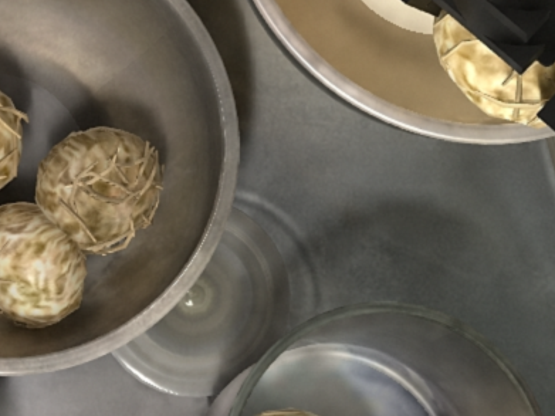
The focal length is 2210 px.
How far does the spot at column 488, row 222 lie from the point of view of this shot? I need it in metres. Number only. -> 1.25
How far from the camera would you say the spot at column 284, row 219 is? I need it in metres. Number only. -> 1.23
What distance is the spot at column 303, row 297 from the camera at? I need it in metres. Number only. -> 1.22
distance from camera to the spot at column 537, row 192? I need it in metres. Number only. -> 1.26
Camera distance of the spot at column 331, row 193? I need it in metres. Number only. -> 1.24
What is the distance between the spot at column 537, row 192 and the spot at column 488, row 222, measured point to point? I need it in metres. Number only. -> 0.03
